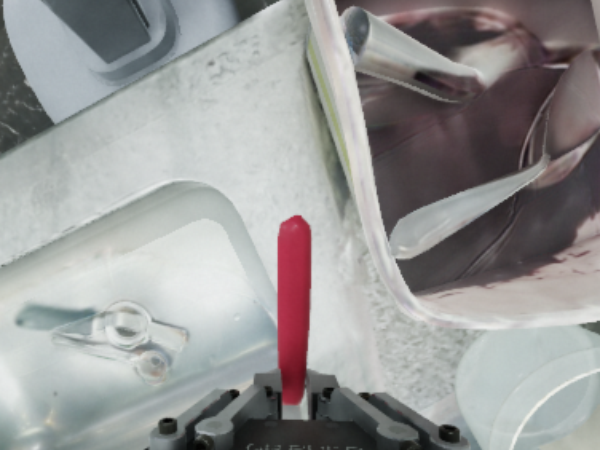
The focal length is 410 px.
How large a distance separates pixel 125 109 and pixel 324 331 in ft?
1.070

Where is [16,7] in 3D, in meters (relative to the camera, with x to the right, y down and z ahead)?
(-0.682, -0.519, 0.946)

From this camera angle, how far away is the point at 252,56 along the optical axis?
0.424m

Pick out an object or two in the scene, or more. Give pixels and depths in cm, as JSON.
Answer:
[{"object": "red handled knife", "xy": [300, 236], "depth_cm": 19.9}]

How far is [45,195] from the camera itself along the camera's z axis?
0.431m

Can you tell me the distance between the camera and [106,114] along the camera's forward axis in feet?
1.389

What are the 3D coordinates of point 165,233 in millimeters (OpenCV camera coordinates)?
(-211, 15, 612)

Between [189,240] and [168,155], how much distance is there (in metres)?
0.211

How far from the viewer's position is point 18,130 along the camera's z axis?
123.1cm

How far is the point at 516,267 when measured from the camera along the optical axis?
0.333m

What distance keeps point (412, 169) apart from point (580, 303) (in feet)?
0.457

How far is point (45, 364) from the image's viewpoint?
629mm

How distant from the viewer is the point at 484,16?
0.319 m

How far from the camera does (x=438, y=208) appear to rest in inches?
9.90

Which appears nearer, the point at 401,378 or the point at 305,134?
the point at 305,134

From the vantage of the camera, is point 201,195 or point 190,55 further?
point 201,195

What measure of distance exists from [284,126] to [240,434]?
35.5cm
